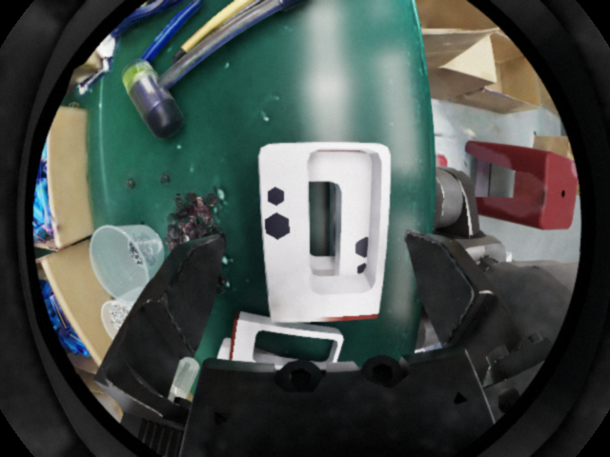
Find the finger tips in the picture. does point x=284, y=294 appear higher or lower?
lower
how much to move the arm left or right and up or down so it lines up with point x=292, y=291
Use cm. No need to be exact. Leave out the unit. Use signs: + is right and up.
-1, -4
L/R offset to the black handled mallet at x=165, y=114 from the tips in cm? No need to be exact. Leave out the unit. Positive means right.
-11
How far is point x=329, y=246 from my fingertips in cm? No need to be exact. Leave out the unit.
10
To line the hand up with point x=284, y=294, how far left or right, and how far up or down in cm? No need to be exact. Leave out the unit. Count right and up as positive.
-2, -4
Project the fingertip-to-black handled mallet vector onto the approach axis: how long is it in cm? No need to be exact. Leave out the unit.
8
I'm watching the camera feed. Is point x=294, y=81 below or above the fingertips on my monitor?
above
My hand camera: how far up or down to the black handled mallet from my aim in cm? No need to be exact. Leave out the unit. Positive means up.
+5
